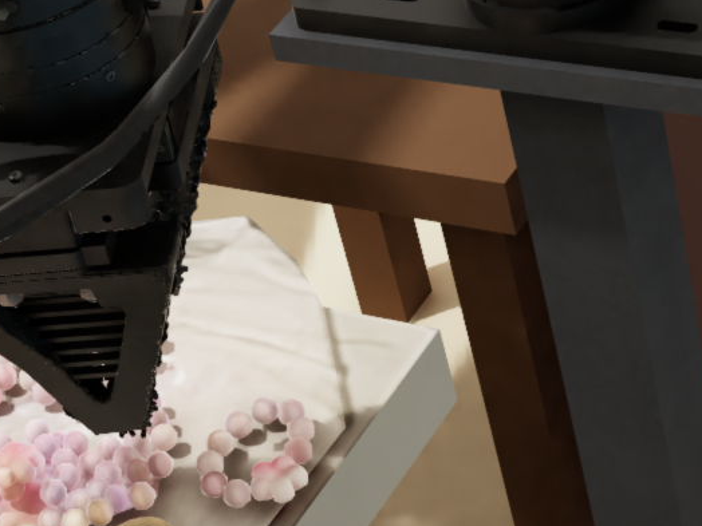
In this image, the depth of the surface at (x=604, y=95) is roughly 86.1 cm.
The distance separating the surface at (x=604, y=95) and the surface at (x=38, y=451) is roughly 25.1 cm.
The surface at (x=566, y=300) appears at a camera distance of 96.6 cm.
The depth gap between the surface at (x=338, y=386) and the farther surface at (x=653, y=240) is 18.7 cm.
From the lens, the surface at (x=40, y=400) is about 77.5 cm away.
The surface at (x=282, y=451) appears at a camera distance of 74.0 cm.
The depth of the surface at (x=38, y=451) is 73.3 cm.
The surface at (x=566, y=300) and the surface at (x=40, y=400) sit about 26.6 cm from each other.
